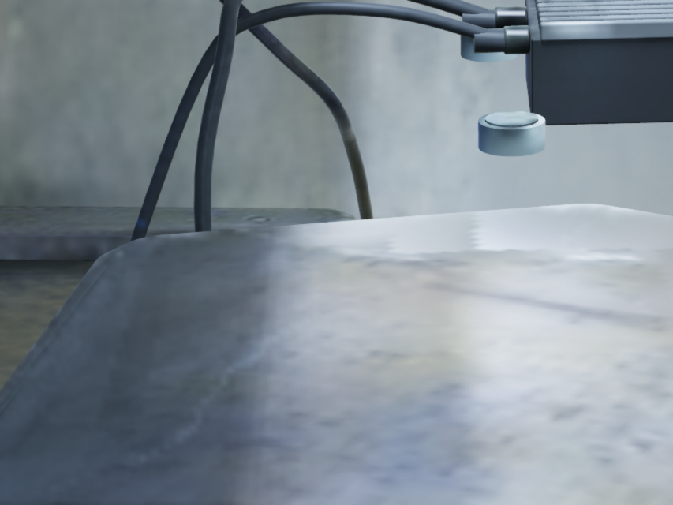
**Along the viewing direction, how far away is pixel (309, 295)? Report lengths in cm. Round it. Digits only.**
92

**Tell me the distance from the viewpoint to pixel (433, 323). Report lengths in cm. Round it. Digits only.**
89

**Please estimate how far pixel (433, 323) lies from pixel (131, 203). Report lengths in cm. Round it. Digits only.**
114

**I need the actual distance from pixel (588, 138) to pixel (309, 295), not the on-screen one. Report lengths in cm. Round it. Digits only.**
109

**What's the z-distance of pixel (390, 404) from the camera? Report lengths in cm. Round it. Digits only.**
82

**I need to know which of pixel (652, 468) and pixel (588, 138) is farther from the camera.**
pixel (588, 138)

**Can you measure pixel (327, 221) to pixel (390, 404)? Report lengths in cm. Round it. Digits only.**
112

